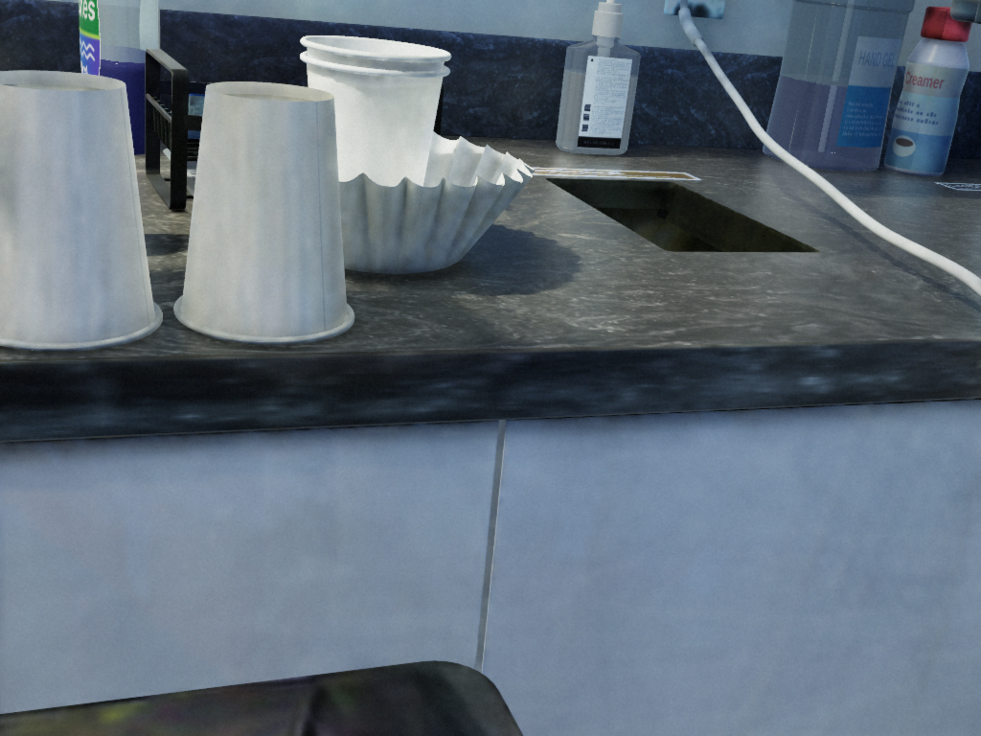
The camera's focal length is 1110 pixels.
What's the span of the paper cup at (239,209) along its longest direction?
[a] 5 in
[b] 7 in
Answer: [a]
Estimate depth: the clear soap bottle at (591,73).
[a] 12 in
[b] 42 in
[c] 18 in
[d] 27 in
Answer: [b]
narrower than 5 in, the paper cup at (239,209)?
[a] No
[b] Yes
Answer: [b]
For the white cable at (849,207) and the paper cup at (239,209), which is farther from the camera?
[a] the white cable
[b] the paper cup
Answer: [a]
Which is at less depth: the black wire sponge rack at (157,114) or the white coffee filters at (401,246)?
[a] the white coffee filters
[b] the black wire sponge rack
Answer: [a]
